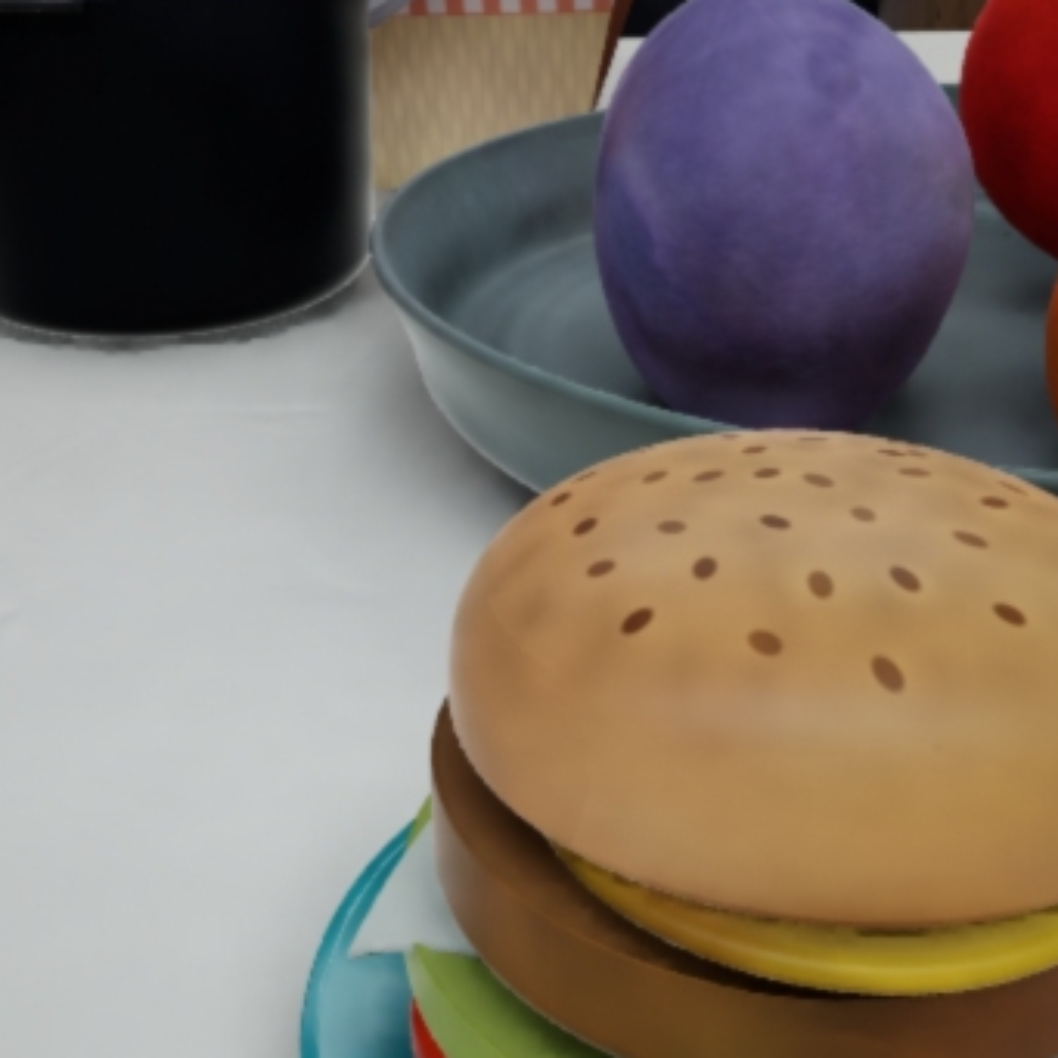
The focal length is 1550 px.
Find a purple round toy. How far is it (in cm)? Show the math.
Pixel: (839, 181)
Edge pixels: (593, 197), (973, 210)
Size in pixels = √((973 - 593)² + (210 - 197)²) = 380 px
Real size ≈ 6.5 cm
Depth = focal length × real size / size in pixels = 1550 × 6.5 / 380 = 26.5 cm
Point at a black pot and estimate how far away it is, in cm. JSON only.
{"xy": [107, 175], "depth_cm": 34.3}
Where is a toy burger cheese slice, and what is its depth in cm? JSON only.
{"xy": [798, 950], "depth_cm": 11.1}
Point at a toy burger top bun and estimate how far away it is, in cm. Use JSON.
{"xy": [628, 684], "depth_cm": 11.8}
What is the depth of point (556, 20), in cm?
44.3
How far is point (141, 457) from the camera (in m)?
0.310
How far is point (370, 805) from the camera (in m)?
0.206
